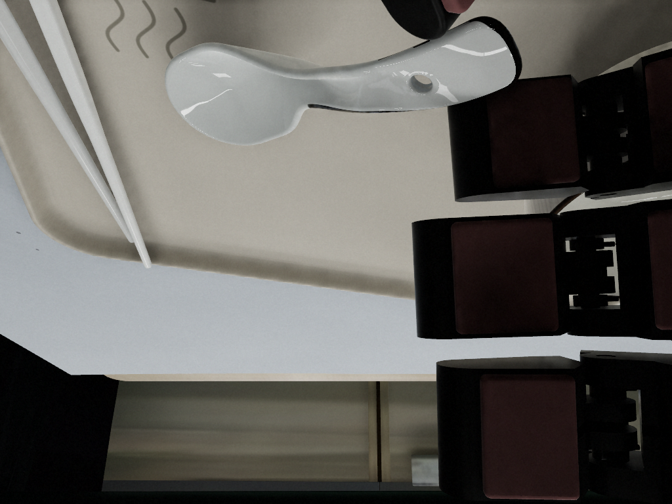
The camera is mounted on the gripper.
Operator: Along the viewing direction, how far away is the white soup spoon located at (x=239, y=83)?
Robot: 18.9 centimetres
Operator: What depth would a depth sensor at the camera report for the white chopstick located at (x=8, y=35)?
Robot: 18.2 centimetres
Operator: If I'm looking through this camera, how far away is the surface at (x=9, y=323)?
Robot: 46.9 centimetres
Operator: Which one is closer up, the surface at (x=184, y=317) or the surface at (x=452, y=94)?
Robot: the surface at (x=452, y=94)
